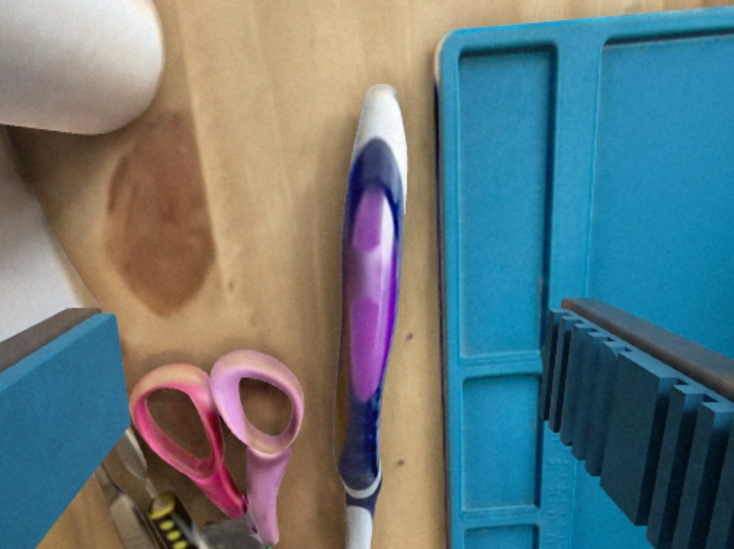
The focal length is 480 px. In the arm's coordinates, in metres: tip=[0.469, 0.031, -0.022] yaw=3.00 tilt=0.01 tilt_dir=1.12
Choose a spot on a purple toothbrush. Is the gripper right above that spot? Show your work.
Purple toothbrush: pixel (362, 353)
Going straight down, the gripper lands at: (331, 280)
Offset right in the image ≈ 0.009 m
Offset up in the image ≈ -0.019 m
Image right, in the arm's axes = (cos(yaw), sin(yaw)) = (cos(3.00), sin(3.00)) = (-0.990, 0.141)
Image up, in the arm's axes = (-sin(yaw), cos(yaw)) = (-0.141, -0.990)
Move = offset right · image right + offset up · image up = 0.009 · (-0.990, 0.141) + (-0.019) · (-0.141, -0.990) = (-0.006, 0.020) m
Target = tip + move = (0.469, 0.031) + (-0.006, 0.020) = (0.463, 0.051) m
Length of the move = √((-0.006)² + 0.020²) = 0.021 m
Lined up (within 0.02 m)? 0.021 ≥ 0.02, so no
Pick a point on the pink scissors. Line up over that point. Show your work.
Pink scissors: pixel (272, 461)
Going straight down, the gripper lands at: (331, 280)
Offset right in the image ≈ -0.020 m
Offset up in the image ≈ -0.057 m
Image right, in the arm's axes = (cos(yaw), sin(yaw)) = (cos(3.00), sin(3.00)) = (-0.990, 0.141)
Image up, in the arm's axes = (-sin(yaw), cos(yaw)) = (-0.141, -0.990)
Move = offset right · image right + offset up · image up = -0.020 · (-0.990, 0.141) + (-0.057) · (-0.141, -0.990) = (0.028, 0.054) m
Target = tip + move = (0.469, 0.031) + (0.028, 0.054) = (0.497, 0.085) m
Length of the move = √(0.028² + 0.054²) = 0.061 m
Lined up before moving (within 0.02 m)? 0.061 ≥ 0.02, so no
